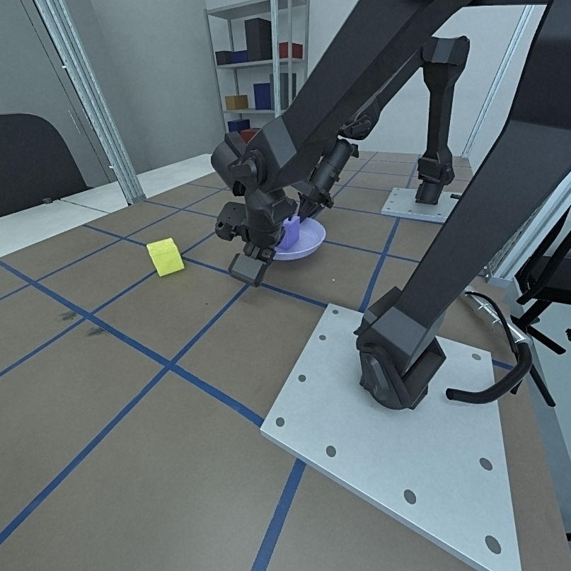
By my estimate, the yellow block at (x=170, y=258) is five hundred thirty-six millimetres from the camera.
The depth gap between the spot at pixel (x=258, y=460) and the farther light purple plate at (x=310, y=229) is three hundred forty-six millimetres.
From the lens, the spot at pixel (x=222, y=243) is about six hundred sixty-two millimetres away.
Relative to the camera, the spot at pixel (x=261, y=161) sits at a depth of two hundred fifty millimetres.
Taking depth into account, the yellow block at (x=170, y=258) and the light purple plate at (x=310, y=229) are three hundred fifty-four millimetres apart.
Measured from the camera, the spot at pixel (x=216, y=549) is two hundred fourteen millimetres away.
